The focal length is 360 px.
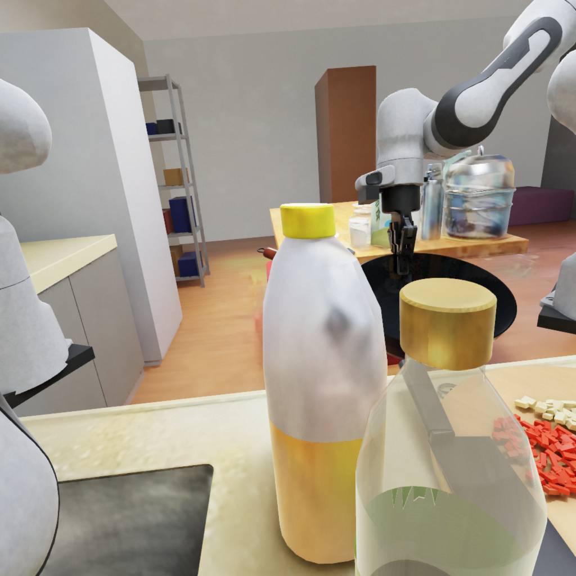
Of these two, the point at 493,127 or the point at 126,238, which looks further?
the point at 126,238

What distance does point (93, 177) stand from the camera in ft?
5.797

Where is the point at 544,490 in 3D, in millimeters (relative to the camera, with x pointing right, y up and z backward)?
(199, -157, -279)

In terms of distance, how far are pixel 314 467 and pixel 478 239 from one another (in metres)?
1.398

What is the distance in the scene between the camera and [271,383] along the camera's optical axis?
0.223 meters

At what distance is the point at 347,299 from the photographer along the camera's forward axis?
21.3cm

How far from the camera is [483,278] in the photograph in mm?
662

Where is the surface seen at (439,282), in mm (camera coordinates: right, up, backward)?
(62, 2, -149)

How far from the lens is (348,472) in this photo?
22.8cm

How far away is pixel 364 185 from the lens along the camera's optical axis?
0.694 metres

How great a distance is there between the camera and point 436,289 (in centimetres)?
14.2

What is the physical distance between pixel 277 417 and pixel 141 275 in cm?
189.6

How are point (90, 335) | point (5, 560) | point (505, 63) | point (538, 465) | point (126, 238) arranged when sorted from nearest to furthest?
point (5, 560) → point (538, 465) → point (505, 63) → point (90, 335) → point (126, 238)

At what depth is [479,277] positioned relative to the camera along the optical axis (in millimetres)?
669

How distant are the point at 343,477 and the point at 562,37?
78.7cm

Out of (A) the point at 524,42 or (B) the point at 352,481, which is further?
(A) the point at 524,42

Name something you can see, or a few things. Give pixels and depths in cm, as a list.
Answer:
- chopped garlic (562, 419): 33.9 cm
- side cupboard door (111, 350): 163.2 cm
- plastic cup (358, 230): 142.9 cm

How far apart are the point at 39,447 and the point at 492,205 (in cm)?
149.8
